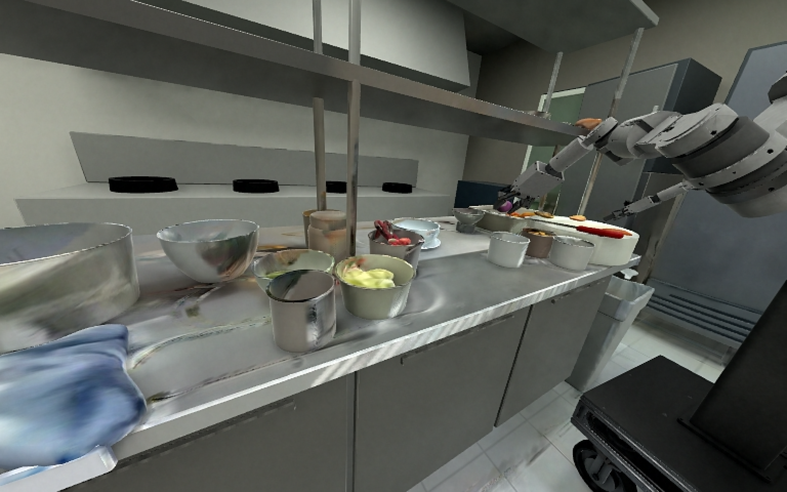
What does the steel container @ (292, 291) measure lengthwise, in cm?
Approx. 14.4 centimetres
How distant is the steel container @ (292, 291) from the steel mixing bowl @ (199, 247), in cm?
Approx. 23.7 centimetres
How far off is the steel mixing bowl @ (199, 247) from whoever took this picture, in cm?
Approx. 50.1 centimetres
